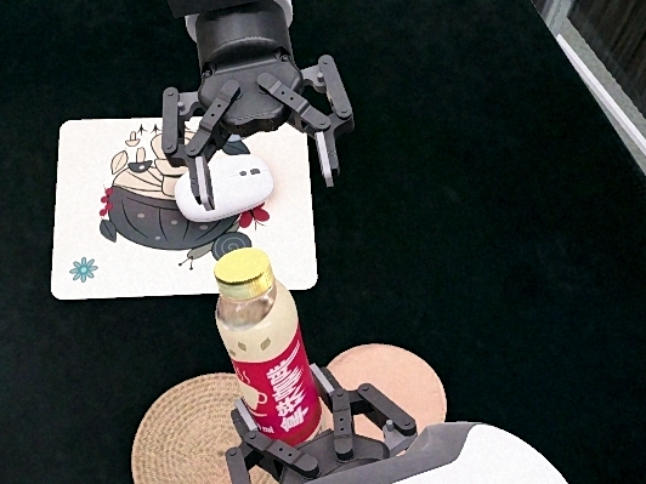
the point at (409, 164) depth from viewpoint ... 1033 millimetres
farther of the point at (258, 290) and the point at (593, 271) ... The point at (593, 271)
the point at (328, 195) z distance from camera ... 1010 millimetres
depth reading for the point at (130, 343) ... 925 millimetres
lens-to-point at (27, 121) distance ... 1033 millimetres
